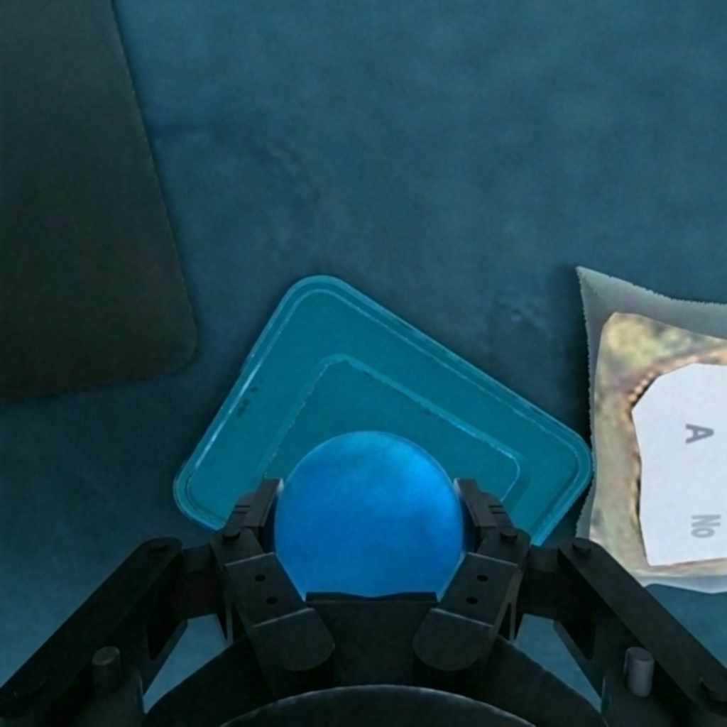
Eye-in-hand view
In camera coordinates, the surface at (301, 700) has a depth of 7 centimeters.
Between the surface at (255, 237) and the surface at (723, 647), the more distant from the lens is the surface at (723, 647).
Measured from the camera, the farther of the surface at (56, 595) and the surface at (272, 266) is the surface at (56, 595).
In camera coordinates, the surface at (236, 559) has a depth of 14 centimeters.
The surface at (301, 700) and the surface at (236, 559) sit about 8 centimeters from each other.
